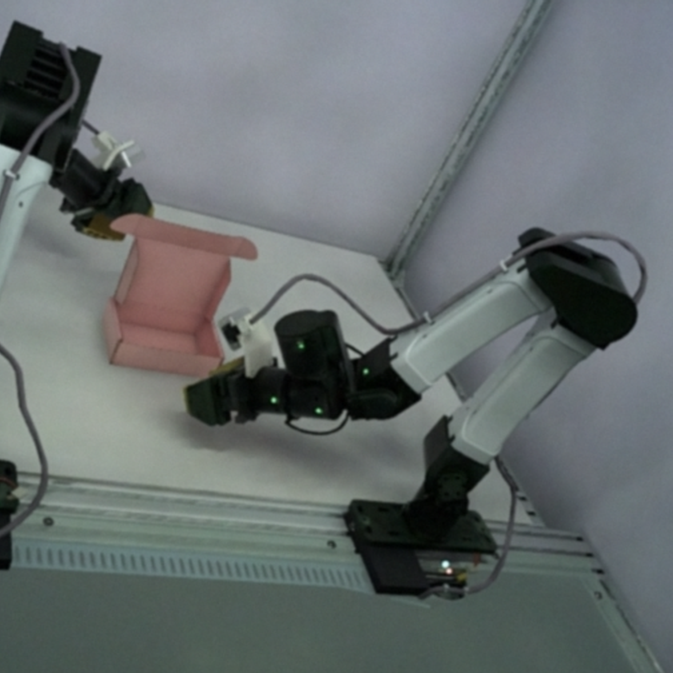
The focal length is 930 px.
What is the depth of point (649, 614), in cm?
124.0
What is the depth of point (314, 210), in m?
1.790
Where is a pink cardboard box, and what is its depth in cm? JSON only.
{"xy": [175, 267], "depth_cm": 128.0}
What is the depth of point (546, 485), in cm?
144.7
